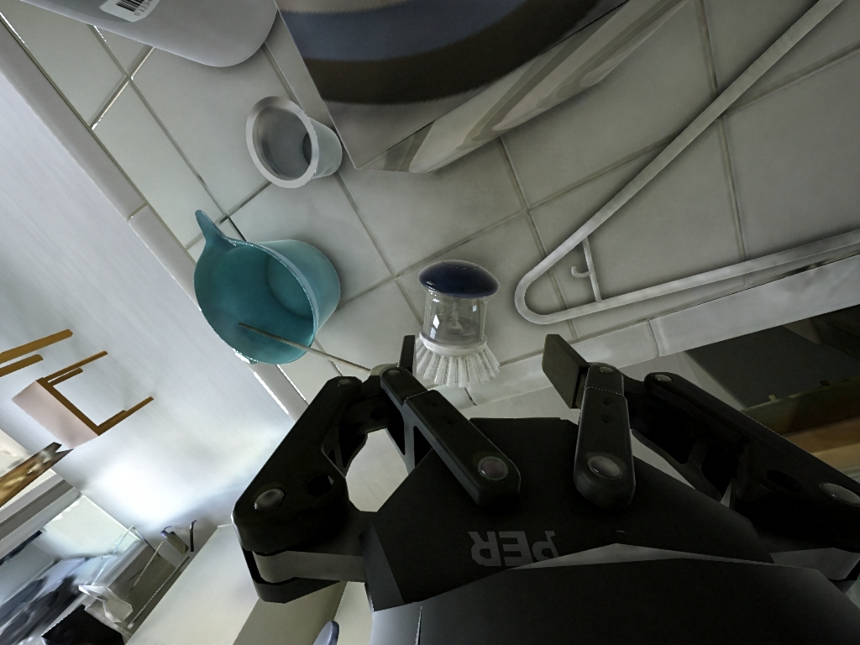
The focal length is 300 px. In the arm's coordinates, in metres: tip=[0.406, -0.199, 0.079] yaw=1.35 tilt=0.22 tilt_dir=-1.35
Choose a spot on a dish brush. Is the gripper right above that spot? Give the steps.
Dish brush: at (445, 329)
Going straight down, the gripper lands at: (480, 317)
Gap right in the picture ≈ -0.022 m
Gap up in the picture ≈ -0.006 m
Picture right, in the arm's axes = (cos(yaw), sin(yaw)) = (cos(1.35), sin(1.35)) = (0.219, 0.976)
Picture up, in the arm's axes = (-sin(yaw), cos(yaw)) = (-0.976, 0.219)
Move = gap right × picture right + gap up × picture up = -0.022 × (0.219, 0.976) + (-0.006) × (-0.976, 0.219) = (0.001, -0.023) m
Target = tip + move = (0.406, -0.199) + (0.001, -0.023) = (0.407, -0.222) m
Length of the move = √(0.001² + (-0.023)²) = 0.023 m
Lined up (within 0.02 m)? 0.023 ≥ 0.02, so no
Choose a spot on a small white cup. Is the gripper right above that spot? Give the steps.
Small white cup: at (272, 136)
Going straight down, the gripper lands at: (480, 317)
Gap right in the picture ≈ -0.139 m
Gap up in the picture ≈ 0.111 m
Picture right, in the arm's axes = (cos(yaw), sin(yaw)) = (cos(1.35), sin(1.35)) = (0.219, 0.976)
Picture up, in the arm's axes = (-sin(yaw), cos(yaw)) = (-0.976, 0.219)
Move = gap right × picture right + gap up × picture up = -0.139 × (0.219, 0.976) + 0.111 × (-0.976, 0.219) = (-0.139, -0.111) m
Target = tip + move = (0.406, -0.199) + (-0.139, -0.111) = (0.267, -0.310) m
Length of the move = √((-0.139)² + (-0.111)²) = 0.178 m
Lined up (within 0.02 m)? 0.178 ≥ 0.02, so no
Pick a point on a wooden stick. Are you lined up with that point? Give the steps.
Wooden stick: at (364, 369)
Going straight down, the gripper lands at: (480, 317)
Gap right in the picture ≈ -0.074 m
Gap up in the picture ≈ -0.028 m
Picture right, in the arm's axes = (cos(yaw), sin(yaw)) = (cos(1.35), sin(1.35)) = (0.219, 0.976)
Picture up, in the arm's axes = (-sin(yaw), cos(yaw)) = (-0.976, 0.219)
Move = gap right × picture right + gap up × picture up = -0.074 × (0.219, 0.976) + (-0.028) × (-0.976, 0.219) = (0.011, -0.078) m
Target = tip + move = (0.406, -0.199) + (0.011, -0.078) = (0.417, -0.277) m
Length of the move = √(0.011² + (-0.078)²) = 0.079 m
Lined up (within 0.02 m)? 0.079 ≥ 0.02, so no
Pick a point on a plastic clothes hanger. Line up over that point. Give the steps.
Plastic clothes hanger: at (781, 258)
Going straight down, the gripper lands at: (480, 317)
Gap right in the picture ≈ 0.181 m
Gap up in the picture ≈ 0.039 m
Picture right, in the arm's axes = (cos(yaw), sin(yaw)) = (cos(1.35), sin(1.35)) = (0.219, 0.976)
Picture up, in the arm's axes = (-sin(yaw), cos(yaw)) = (-0.976, 0.219)
Move = gap right × picture right + gap up × picture up = 0.181 × (0.219, 0.976) + 0.039 × (-0.976, 0.219) = (0.002, 0.185) m
Target = tip + move = (0.406, -0.199) + (0.002, 0.185) = (0.408, -0.014) m
Length of the move = √(0.002² + 0.185²) = 0.185 m
Lined up before the move (within 0.02 m)? 0.185 ≥ 0.02, so no
